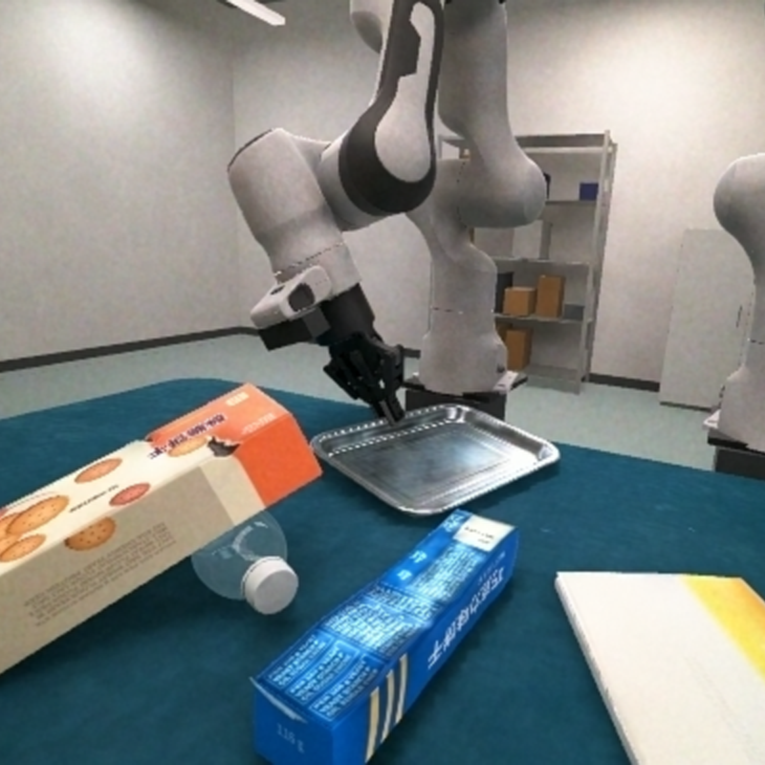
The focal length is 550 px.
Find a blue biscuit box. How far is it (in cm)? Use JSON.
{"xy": [306, 700], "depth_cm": 24.8}
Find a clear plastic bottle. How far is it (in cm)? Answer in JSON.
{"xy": [247, 538], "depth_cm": 36.1}
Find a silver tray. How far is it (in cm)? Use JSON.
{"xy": [446, 442], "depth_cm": 67.6}
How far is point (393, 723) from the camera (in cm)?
28.5
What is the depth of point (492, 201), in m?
0.861
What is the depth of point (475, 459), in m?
0.642
